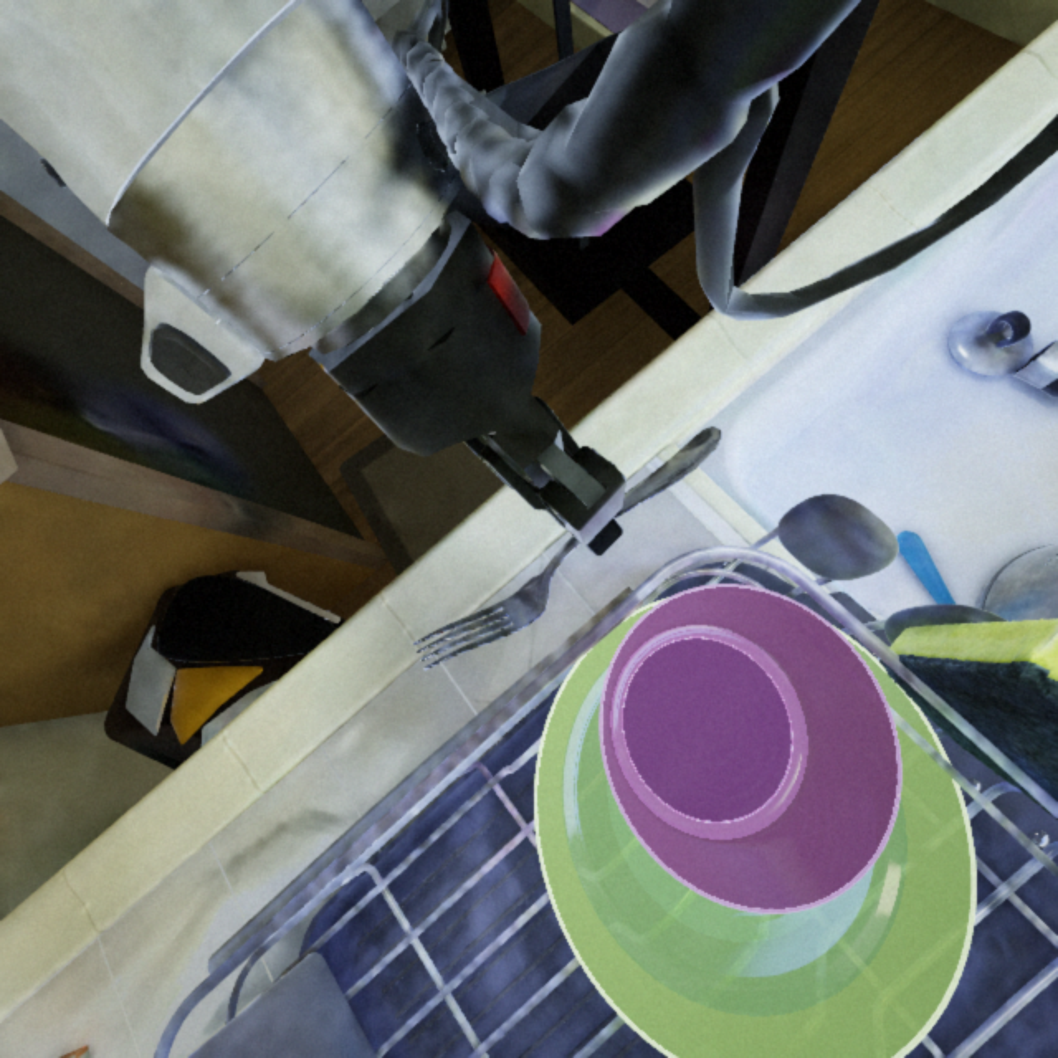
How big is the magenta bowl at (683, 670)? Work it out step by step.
Actual span ≈ 12.1 cm
Opposite edges: (621, 813), (879, 684)
Span in pixels = √((879 − 621)² + (813 − 684)²) = 288 px
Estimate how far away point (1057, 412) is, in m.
0.46
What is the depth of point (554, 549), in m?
0.35
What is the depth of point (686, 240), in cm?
141.9
